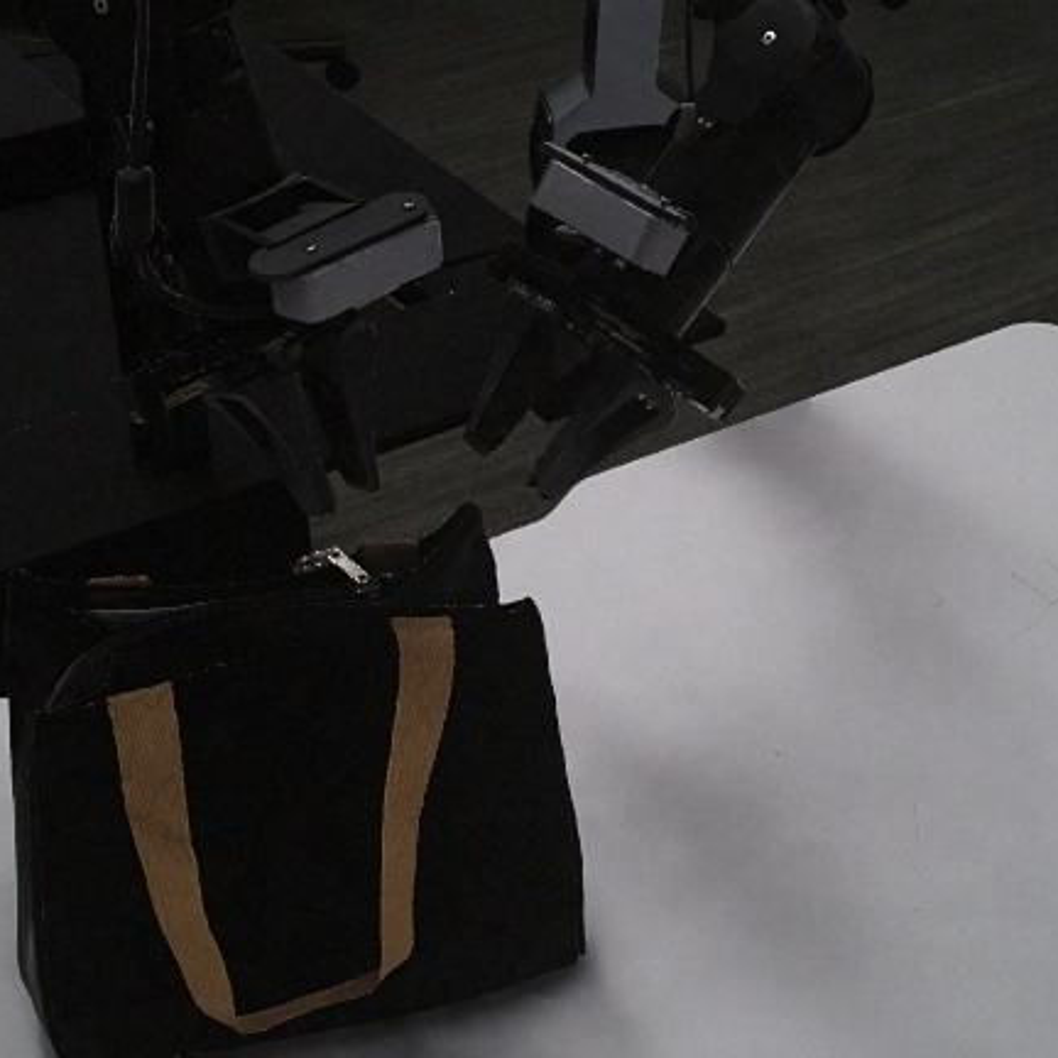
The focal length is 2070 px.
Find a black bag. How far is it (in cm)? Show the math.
Position in the image: (199, 833)
Edge pixels: (14, 825), (562, 744)
Apparent span = √((562 - 14)² + (825 - 744)²) = 554 px
Actual span ≈ 23.8 cm
Depth = focal length · actual span / apparent span = 2070 · 23.8 / 554 = 88.9 cm
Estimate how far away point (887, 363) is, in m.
2.87
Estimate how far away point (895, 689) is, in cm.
114.5
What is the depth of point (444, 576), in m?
0.96
